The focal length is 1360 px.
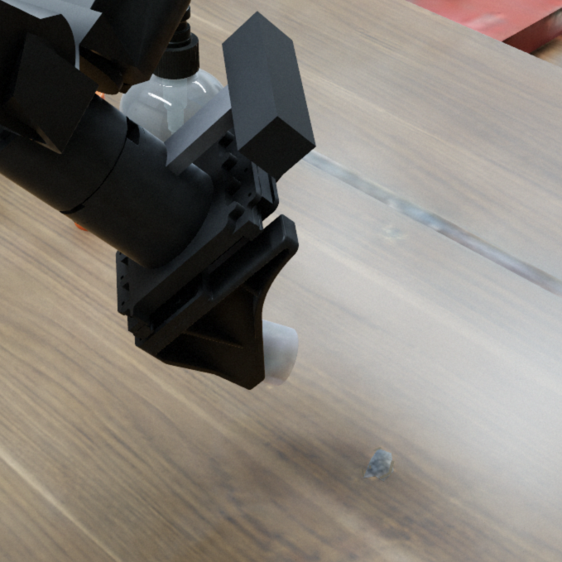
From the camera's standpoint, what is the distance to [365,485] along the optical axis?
76.4 cm

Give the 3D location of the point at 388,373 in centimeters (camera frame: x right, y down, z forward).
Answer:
(6.7, 5.7, 84.2)

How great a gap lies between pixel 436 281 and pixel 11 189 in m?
0.321

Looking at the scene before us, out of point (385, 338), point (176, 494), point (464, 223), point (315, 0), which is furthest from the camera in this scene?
point (315, 0)

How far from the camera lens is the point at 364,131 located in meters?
1.078

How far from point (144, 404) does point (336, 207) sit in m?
0.249

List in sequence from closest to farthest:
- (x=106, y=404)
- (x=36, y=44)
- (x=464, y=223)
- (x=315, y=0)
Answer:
(x=36, y=44) → (x=106, y=404) → (x=464, y=223) → (x=315, y=0)

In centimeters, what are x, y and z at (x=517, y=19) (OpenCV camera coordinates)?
(23.1, -25.5, 132.7)

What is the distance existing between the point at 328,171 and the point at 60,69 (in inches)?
18.60

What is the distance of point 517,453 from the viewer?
2.582 ft

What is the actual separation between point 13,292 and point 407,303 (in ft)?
0.856

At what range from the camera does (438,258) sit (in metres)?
0.941

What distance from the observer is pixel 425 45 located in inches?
47.19

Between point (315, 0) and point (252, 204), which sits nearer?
point (252, 204)

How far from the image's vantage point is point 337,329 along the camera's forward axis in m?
0.876

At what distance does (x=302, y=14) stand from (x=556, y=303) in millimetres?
458

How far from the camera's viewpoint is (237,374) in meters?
0.734

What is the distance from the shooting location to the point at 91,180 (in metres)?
0.631

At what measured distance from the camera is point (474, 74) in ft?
3.797

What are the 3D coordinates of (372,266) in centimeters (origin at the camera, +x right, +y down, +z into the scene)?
(6.2, -1.0, 93.2)

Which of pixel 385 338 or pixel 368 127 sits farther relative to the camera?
pixel 368 127

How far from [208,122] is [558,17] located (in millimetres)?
798
